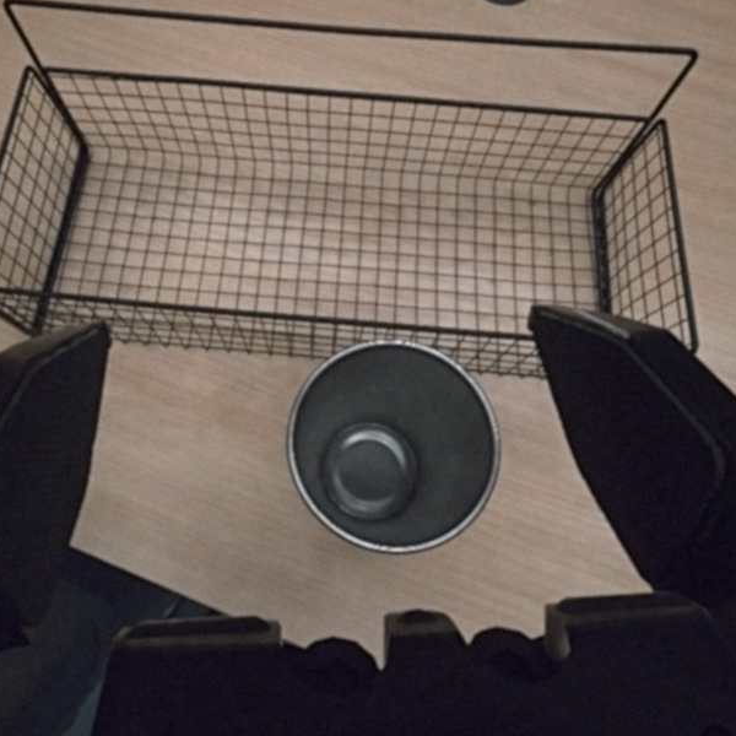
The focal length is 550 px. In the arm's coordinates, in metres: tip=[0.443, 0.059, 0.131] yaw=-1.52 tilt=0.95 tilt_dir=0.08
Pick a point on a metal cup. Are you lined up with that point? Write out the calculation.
Metal cup: at (423, 481)
Going straight down, the gripper lands at: (321, 462)
Gap right in the picture: about 0.056 m
Gap up in the picture: about -0.015 m
Picture right, in the arm's axes = (cos(yaw), sin(yaw)) = (cos(-1.52), sin(-1.52)) = (0.051, -0.999)
Picture up, in the arm's axes = (-sin(yaw), cos(yaw)) = (0.999, 0.051)
Move = gap right * picture right + gap up * picture up = 0.056 * (0.051, -0.999) + (-0.015) * (0.999, 0.051) = (-0.012, -0.057) m
New position = tip + move = (0.443, 0.059) + (-0.012, -0.057) = (0.431, 0.002) m
Length of the move = sqrt((-0.012)^2 + (-0.057)^2) = 0.058 m
Lined up (within 0.02 m)? 0.058 >= 0.02, so no
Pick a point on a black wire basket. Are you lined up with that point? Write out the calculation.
Black wire basket: at (209, 19)
Going straight down, the gripper lands at: (321, 462)
Gap right in the picture: about -0.049 m
Gap up in the picture: about 0.213 m
Picture right, in the arm's axes = (cos(yaw), sin(yaw)) = (cos(-1.52), sin(-1.52)) = (0.051, -0.999)
Picture up, in the arm's axes = (-sin(yaw), cos(yaw)) = (0.999, 0.051)
Move = gap right * picture right + gap up * picture up = -0.049 * (0.051, -0.999) + 0.213 * (0.999, 0.051) = (0.210, 0.060) m
New position = tip + move = (0.443, 0.059) + (0.210, 0.060) = (0.653, 0.119) m
Length of the move = sqrt(0.210^2 + 0.060^2) = 0.218 m
Lined up (within 0.02 m)? 0.218 >= 0.02, so no
